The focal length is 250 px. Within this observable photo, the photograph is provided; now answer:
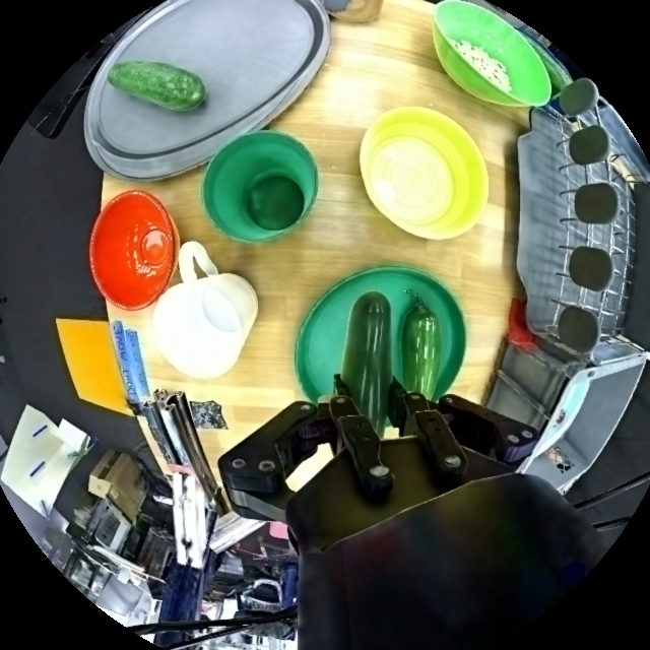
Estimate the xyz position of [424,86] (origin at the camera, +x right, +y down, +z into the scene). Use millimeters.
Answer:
(108, -260, 168)

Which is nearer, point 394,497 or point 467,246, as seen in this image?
point 394,497

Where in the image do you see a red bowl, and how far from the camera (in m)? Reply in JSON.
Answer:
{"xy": [142, 262], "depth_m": 0.214}

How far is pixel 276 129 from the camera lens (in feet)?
0.605

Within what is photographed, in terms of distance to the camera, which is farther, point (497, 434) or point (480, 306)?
point (480, 306)

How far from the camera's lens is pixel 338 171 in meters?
0.202

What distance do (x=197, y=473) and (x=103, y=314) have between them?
4.140 ft

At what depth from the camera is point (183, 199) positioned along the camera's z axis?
0.200m

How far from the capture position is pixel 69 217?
0.770m

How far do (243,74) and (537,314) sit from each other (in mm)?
437

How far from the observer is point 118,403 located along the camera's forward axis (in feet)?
3.777

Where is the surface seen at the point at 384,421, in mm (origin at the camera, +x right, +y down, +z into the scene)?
(38, 62, 148)

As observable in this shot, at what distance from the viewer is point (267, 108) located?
0.553ft

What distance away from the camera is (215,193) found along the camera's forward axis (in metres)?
0.145

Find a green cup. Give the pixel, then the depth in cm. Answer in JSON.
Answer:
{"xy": [260, 205], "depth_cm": 20.7}

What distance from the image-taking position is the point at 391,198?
0.210 m

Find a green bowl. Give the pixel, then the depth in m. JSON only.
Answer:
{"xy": [462, 78], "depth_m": 0.135}

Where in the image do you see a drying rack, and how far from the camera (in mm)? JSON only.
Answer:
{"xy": [596, 274], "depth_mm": 121}

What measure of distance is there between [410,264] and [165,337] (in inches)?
9.15

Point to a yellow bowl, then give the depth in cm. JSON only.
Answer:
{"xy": [445, 192], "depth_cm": 20.9}

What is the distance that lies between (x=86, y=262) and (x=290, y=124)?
1422mm

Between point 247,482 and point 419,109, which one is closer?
point 247,482

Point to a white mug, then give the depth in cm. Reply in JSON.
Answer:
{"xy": [209, 311], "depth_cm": 23.7}
